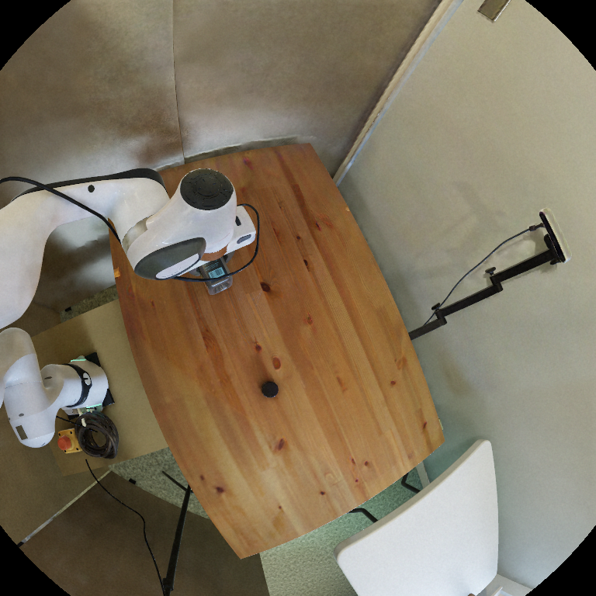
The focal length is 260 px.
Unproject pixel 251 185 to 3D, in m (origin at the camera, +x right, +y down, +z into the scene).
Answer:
(-0.145, -0.349, 0.738)

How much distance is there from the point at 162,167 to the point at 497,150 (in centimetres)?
102.7

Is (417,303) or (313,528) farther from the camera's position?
(417,303)

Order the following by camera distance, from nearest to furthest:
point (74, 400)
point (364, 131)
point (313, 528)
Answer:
point (74, 400) < point (313, 528) < point (364, 131)

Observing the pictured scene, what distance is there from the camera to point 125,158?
1.877ft

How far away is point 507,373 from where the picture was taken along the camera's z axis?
675 millimetres

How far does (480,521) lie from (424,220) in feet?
4.298

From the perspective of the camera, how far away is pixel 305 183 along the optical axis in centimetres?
79.0

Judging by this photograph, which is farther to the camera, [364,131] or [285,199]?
[364,131]

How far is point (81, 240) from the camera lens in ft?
2.455

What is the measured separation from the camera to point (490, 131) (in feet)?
1.561

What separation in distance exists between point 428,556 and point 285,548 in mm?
937

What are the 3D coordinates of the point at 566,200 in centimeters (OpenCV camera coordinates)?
(66.7, -24.2, 35.7)

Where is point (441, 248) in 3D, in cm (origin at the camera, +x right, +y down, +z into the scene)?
(52.1, -17.8, 82.4)

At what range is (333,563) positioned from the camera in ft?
3.443

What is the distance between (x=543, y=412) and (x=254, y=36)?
141.5 cm

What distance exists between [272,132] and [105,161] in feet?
1.902

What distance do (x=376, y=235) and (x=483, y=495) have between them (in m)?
1.272

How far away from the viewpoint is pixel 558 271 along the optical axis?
43.9 centimetres

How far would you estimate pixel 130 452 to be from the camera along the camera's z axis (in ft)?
1.923

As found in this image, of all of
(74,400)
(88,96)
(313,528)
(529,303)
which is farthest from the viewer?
(529,303)

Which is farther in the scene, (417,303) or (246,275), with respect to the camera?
(417,303)

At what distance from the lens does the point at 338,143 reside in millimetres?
1031
